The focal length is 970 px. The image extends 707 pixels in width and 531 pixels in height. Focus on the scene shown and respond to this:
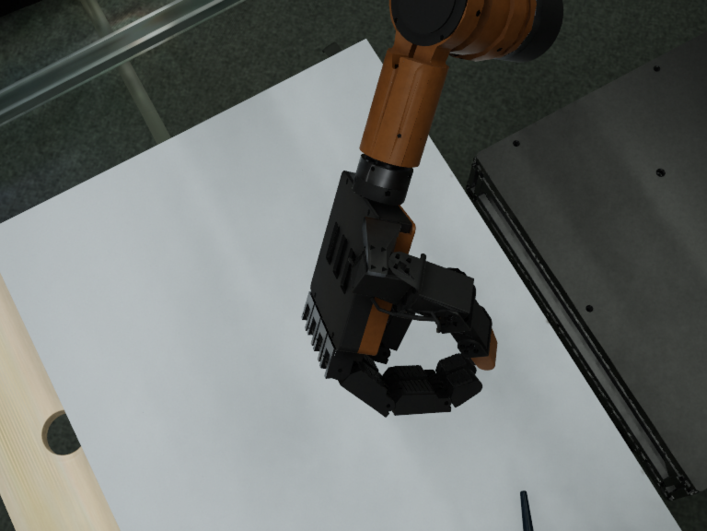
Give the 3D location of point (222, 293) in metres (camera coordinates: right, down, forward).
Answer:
(-0.146, 0.031, 1.079)

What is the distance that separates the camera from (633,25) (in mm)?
1903

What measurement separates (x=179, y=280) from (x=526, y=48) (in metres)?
0.478

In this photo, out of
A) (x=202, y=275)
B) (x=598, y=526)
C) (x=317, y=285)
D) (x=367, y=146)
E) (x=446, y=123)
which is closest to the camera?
(x=367, y=146)

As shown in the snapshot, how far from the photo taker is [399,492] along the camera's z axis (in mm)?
1011

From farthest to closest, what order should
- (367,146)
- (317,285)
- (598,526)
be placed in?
(598,526) → (317,285) → (367,146)

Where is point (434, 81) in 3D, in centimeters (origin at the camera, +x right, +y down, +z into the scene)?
(6.3, -14.2, 75.5)

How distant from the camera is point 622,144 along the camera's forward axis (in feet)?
4.515

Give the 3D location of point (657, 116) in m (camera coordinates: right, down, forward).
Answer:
(0.432, -0.211, 1.389)

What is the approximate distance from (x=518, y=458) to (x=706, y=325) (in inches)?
16.50

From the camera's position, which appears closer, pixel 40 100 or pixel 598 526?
pixel 598 526

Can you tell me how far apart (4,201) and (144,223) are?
811 mm

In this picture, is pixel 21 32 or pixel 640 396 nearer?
pixel 640 396

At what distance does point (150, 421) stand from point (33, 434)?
0.134 meters

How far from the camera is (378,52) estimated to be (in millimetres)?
1890

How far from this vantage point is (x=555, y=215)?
52.89 inches

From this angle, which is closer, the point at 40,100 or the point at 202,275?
the point at 202,275

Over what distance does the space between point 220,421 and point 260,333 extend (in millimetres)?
105

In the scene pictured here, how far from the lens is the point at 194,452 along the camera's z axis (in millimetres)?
1025

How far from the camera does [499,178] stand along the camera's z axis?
1361 mm

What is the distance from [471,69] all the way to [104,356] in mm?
1070

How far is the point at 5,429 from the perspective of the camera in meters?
1.056

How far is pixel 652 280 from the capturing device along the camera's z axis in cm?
131.3
